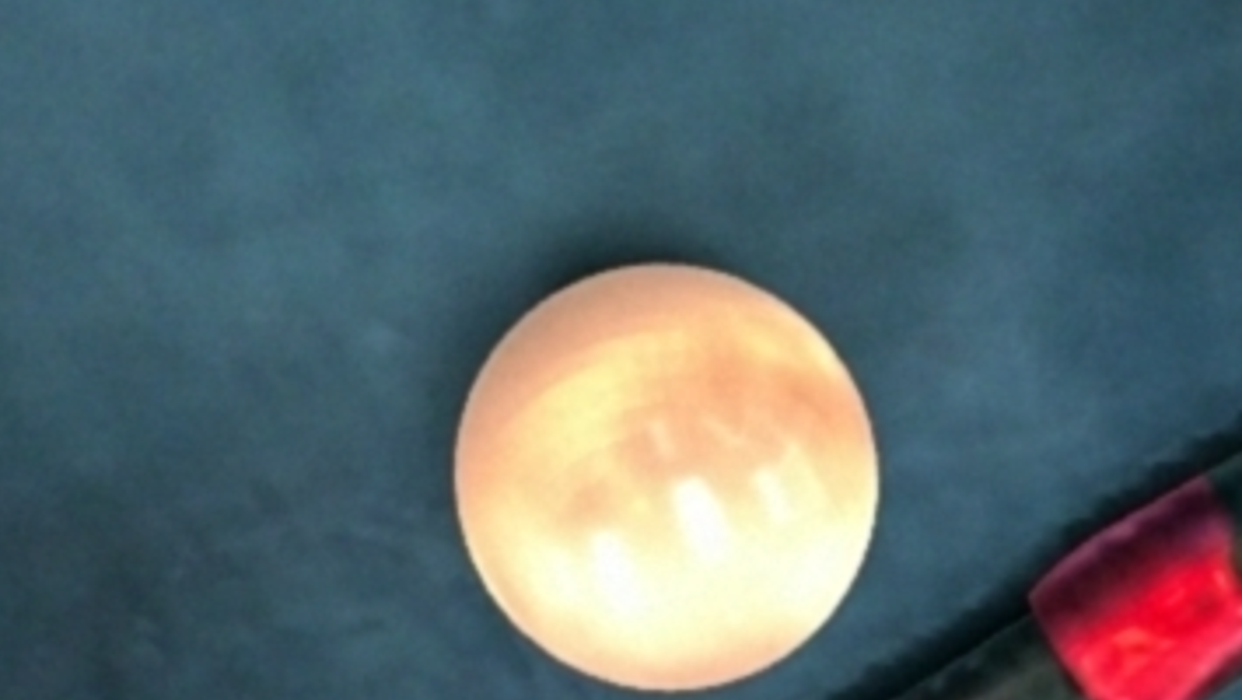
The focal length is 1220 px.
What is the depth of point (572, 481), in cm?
15.5
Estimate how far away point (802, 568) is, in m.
0.156
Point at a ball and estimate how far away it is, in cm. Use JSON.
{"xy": [652, 516], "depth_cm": 15.1}
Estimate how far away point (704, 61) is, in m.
0.184
